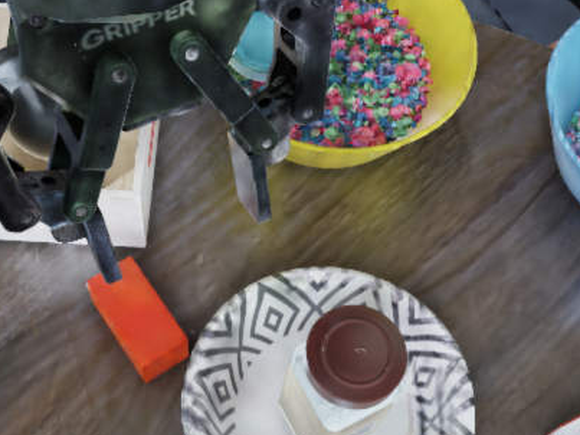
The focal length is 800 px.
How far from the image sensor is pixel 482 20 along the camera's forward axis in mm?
1469

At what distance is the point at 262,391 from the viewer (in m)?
0.444

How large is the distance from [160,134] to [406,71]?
0.166 meters

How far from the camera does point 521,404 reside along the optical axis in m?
0.459

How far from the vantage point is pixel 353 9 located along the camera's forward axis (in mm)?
549

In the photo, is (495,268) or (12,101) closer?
(12,101)

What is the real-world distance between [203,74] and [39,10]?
61 mm

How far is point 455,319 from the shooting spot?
480 millimetres

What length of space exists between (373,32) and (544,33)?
3.395ft

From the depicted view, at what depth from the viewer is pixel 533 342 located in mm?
478

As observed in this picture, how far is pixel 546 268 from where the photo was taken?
1.647 feet

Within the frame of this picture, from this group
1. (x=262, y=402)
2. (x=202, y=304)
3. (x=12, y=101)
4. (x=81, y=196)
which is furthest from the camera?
(x=202, y=304)

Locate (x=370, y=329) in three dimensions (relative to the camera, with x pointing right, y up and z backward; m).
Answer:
(0.035, -0.049, -0.353)

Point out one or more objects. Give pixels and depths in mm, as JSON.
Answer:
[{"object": "red block", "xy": [127, 317], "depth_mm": 431}]

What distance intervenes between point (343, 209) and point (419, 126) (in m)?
0.070

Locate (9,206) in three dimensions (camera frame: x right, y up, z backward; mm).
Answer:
(-96, 4, -271)

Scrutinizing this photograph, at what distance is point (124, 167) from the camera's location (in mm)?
505

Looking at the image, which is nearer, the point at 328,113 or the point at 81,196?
the point at 81,196
